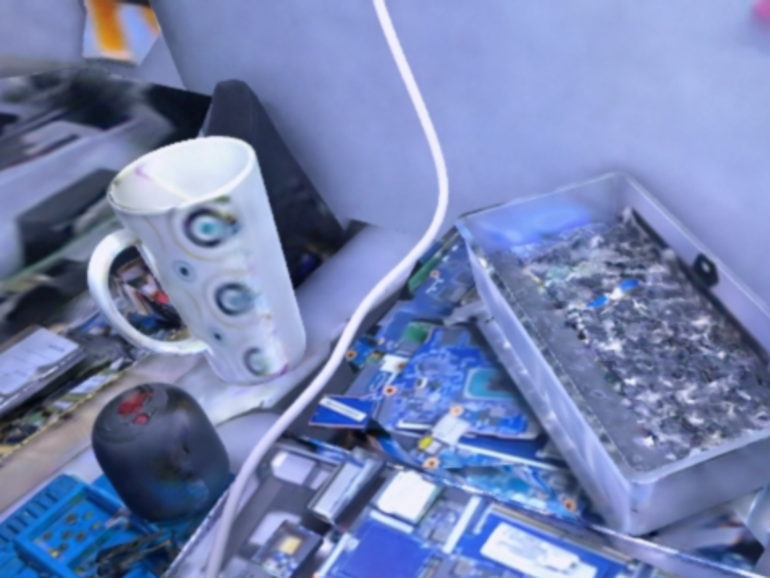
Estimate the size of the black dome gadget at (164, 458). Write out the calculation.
Physical size ≈ 8.2 cm
Edge pixels: (121, 391), (198, 511)
Size in pixels = √((198 − 121)² + (511 − 391)²) = 143 px
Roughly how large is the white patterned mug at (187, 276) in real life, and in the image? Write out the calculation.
Physical size ≈ 14.4 cm
Edge pixels: (153, 152), (212, 367)
Size in pixels = √((212 − 153)² + (367 − 152)²) = 223 px
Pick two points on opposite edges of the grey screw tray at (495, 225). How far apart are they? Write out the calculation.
Physical size ≈ 12.1 cm
Edge pixels: (544, 398), (737, 276)
Size in pixels = √((737 − 544)² + (398 − 276)²) = 228 px
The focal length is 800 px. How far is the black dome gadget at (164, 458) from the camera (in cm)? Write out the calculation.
Depth = focal length × physical size ÷ size in pixels = 800 × 8.2 ÷ 143 = 45.9 cm
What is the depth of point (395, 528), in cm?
38.4
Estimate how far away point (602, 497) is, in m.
0.404
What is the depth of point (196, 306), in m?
0.500
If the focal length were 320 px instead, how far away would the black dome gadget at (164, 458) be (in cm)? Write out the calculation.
Depth = focal length × physical size ÷ size in pixels = 320 × 8.2 ÷ 143 = 18.3 cm
